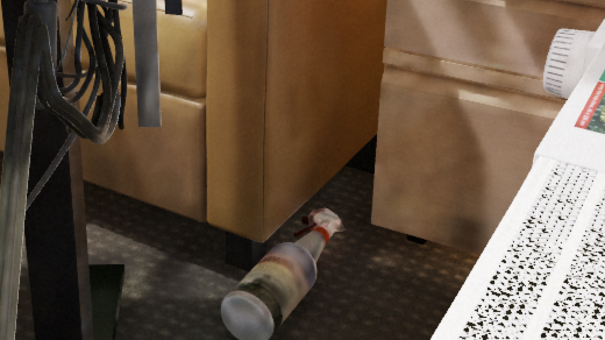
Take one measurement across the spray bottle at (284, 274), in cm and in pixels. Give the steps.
Actual span ~ 8.3 cm
Opposite edges: (265, 256), (305, 294)
Span in the image = sqrt((305 - 265)**2 + (294 - 256)**2) = 55 px
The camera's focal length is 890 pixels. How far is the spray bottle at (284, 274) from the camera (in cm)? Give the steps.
Depth = focal length * actual span / span in the image = 890 * 8.3 / 55 = 134.3 cm
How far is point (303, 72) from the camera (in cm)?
130.4
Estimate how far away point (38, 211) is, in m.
0.900
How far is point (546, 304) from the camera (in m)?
0.427
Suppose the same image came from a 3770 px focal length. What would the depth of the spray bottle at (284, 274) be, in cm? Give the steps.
Depth = focal length * actual span / span in the image = 3770 * 8.3 / 55 = 568.9 cm
